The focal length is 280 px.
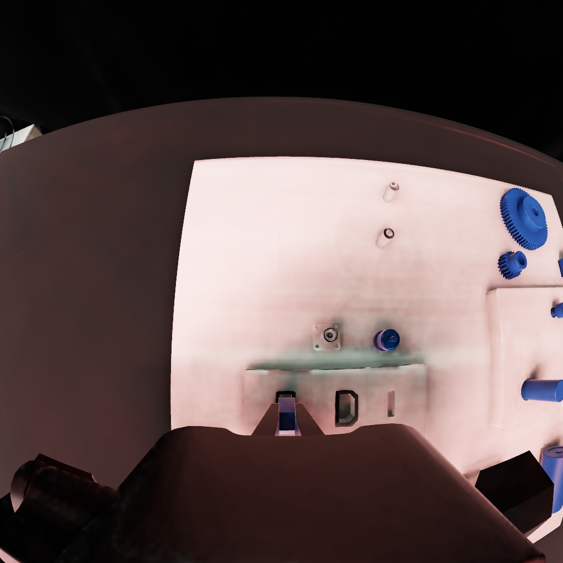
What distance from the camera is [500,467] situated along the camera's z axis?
0.194 ft

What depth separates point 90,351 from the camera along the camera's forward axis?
0.179 m

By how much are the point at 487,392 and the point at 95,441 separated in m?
0.301

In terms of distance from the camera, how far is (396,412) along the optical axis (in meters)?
0.154

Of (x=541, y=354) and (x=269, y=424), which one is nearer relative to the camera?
(x=269, y=424)

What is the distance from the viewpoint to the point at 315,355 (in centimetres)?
17.3

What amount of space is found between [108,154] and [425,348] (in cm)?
32.8

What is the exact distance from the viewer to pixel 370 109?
237 millimetres

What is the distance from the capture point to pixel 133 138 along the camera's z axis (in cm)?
23.2

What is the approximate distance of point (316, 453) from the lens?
31 mm

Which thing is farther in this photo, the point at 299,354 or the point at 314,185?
the point at 314,185

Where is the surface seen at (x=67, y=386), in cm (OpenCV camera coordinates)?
(-17.3, 8.5, 17.1)

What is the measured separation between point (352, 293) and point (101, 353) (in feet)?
0.620

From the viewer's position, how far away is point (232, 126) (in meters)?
0.231

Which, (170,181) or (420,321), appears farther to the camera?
(170,181)

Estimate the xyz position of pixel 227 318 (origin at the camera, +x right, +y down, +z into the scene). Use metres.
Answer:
(-0.035, 0.024, 0.180)

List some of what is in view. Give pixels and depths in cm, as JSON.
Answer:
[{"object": "blue cylinder", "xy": [529, 386], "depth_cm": 14.1}]

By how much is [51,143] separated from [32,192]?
0.073 meters
